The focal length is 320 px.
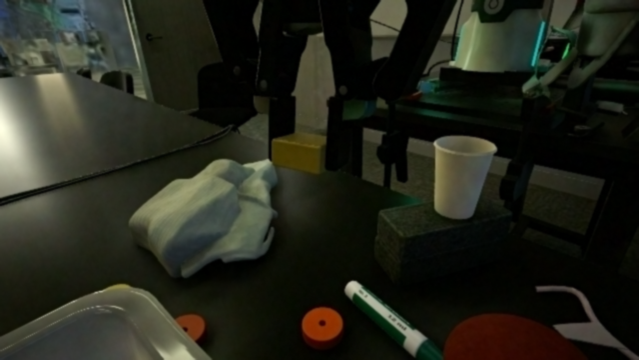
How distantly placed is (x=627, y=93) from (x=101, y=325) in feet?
2.700

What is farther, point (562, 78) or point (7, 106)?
point (7, 106)

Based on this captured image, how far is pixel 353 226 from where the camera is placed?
42.5 centimetres

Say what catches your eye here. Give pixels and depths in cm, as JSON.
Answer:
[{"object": "cloth", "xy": [202, 222], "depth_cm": 33.7}, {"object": "yellow block", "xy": [307, 159], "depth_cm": 17.6}, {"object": "cup", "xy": [464, 178], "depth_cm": 29.6}, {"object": "orange disc", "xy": [319, 320], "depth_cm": 27.4}, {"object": "grey block", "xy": [412, 268], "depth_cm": 31.6}]

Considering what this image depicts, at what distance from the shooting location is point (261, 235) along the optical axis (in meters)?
0.371

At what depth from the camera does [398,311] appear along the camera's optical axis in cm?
29.5

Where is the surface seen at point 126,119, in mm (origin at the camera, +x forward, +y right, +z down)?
(1013, -609, -191)

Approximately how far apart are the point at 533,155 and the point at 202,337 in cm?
51.7

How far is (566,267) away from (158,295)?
16.78 inches

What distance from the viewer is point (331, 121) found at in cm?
16.8

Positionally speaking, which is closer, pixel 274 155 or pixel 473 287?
pixel 274 155

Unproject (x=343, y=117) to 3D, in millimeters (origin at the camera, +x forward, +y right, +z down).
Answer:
(168, 13, -33)

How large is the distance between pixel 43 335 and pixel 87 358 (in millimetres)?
27

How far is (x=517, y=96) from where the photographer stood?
63.6 cm

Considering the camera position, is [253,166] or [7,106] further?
[7,106]

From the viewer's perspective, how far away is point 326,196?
0.505 m

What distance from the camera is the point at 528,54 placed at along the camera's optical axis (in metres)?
0.587

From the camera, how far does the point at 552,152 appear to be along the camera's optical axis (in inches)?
19.14
